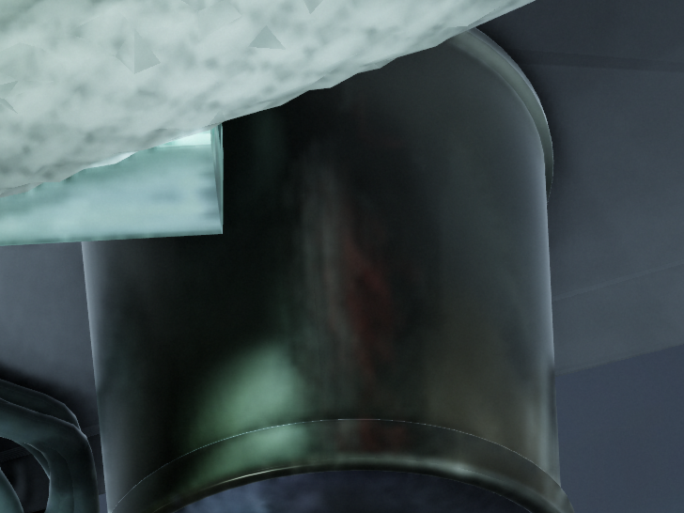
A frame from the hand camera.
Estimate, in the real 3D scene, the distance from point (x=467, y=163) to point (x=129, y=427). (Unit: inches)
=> ~2.0 inches.
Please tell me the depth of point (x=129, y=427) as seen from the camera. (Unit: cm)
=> ~13.4 centimeters.
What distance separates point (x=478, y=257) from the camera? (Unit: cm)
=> ~14.0 centimeters.
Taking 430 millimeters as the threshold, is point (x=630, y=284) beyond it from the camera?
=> No.
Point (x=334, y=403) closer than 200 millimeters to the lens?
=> Yes.
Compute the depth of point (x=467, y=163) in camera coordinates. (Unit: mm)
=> ~148 millimeters.
